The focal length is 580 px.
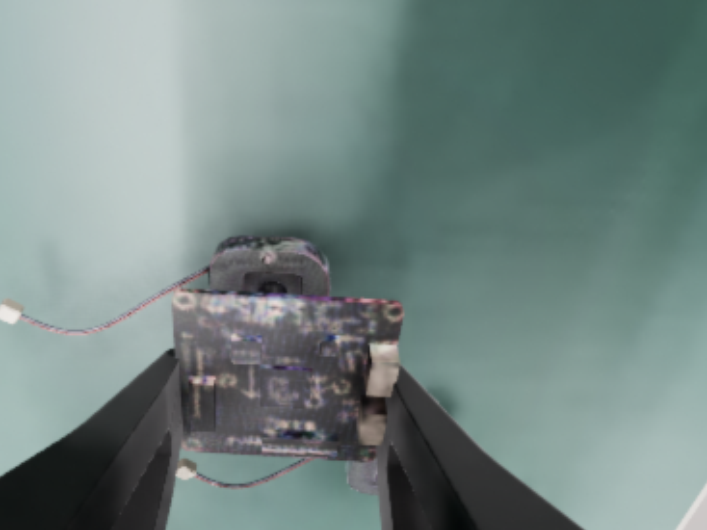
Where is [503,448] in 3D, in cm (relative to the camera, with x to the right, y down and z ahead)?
(4.2, 5.2, 17.3)

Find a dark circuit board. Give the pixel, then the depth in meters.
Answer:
(334, 409), 0.107 meters

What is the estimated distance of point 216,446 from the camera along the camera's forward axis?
0.362 feet

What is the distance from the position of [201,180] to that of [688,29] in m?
0.098

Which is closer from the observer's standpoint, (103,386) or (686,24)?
(686,24)

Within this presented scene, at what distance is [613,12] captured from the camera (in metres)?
0.111

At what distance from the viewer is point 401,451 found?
9.1 cm

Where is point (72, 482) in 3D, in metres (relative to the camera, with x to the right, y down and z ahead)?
(-0.030, 0.024, 0.060)

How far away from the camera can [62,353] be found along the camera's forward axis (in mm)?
144

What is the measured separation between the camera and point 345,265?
0.136m

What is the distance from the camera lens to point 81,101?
4.32 inches

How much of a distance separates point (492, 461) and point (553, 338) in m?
0.084

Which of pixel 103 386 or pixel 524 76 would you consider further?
pixel 103 386

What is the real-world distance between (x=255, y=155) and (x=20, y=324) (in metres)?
0.077

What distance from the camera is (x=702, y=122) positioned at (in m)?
0.124

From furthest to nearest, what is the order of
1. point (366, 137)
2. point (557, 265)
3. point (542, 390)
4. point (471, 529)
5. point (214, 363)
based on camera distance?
point (542, 390) > point (557, 265) > point (366, 137) > point (214, 363) > point (471, 529)

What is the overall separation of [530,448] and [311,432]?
0.089 metres

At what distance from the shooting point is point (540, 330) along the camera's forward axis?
15.1cm
